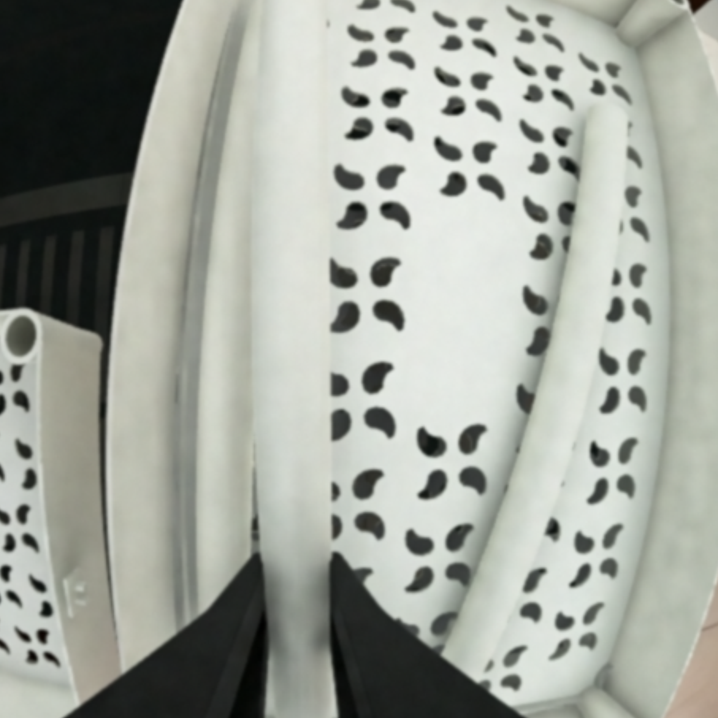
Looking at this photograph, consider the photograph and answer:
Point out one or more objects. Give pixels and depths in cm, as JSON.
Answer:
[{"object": "white perforated tray", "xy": [67, 557], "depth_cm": 13.4}, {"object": "white pole", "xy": [282, 417], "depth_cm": 8.9}]

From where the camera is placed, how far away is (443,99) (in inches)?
5.78

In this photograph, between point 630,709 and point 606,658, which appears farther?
point 606,658

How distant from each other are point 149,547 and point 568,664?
16.7 centimetres

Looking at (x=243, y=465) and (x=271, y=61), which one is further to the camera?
(x=243, y=465)

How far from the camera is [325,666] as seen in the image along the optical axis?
94 mm

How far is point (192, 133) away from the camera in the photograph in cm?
12.4

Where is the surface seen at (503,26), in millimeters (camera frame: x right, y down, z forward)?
(62, -142, 152)

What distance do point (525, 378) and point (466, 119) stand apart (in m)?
0.094

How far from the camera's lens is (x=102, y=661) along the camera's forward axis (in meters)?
0.149

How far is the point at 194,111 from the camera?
0.122 m

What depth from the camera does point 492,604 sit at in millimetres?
124

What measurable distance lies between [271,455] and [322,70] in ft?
0.286

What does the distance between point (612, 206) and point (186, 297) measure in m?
0.141

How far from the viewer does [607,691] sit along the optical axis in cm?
13.8

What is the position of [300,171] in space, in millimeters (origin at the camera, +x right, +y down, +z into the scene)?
(-11, -39, 88)

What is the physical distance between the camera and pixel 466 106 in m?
0.148

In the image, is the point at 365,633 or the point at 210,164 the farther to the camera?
the point at 210,164
